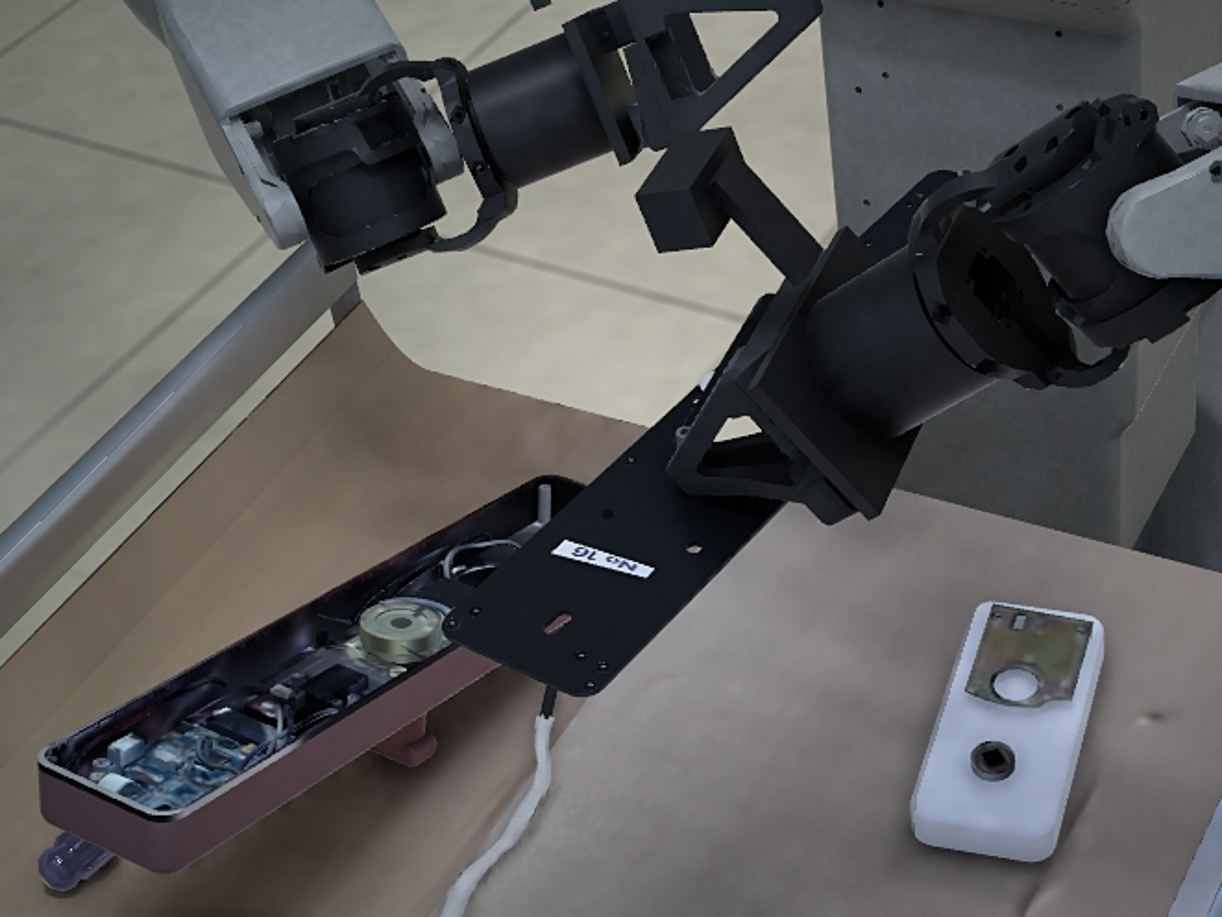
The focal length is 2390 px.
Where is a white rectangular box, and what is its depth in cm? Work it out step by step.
Position in the image: (1010, 823)
Edge pixels: (939, 712), (1081, 748)
Size in pixels = sqrt((1081 - 939)^2 + (748 - 712)^2) = 146 px
Actual size ≈ 6.7 cm
Depth = focal length * actual size / size in pixels = 2390 * 6.7 / 146 = 109.7 cm
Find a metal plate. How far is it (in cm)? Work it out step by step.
Position in the image: (1062, 662)
Edge pixels: (980, 644), (1079, 672)
Size in pixels = sqrt((1079 - 980)^2 + (672 - 644)^2) = 103 px
Actual size ≈ 4.9 cm
Depth = focal length * actual size / size in pixels = 2390 * 4.9 / 103 = 113.7 cm
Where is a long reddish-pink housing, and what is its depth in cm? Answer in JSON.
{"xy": [235, 766], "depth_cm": 102.1}
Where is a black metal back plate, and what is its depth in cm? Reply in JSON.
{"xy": [568, 559], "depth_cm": 90.3}
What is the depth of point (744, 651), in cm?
118.8
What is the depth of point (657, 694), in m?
1.171
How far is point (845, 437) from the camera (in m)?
0.841
